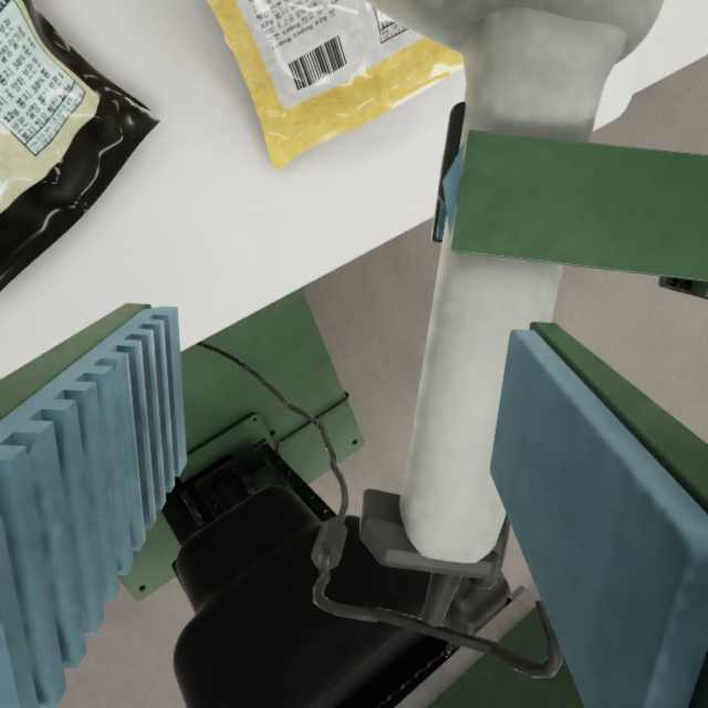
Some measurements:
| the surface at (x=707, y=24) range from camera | 65.5 centimeters |
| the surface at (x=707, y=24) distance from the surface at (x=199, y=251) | 64.4 centimeters |
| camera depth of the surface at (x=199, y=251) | 39.8 centimeters |
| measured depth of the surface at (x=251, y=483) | 93.1 centimeters |
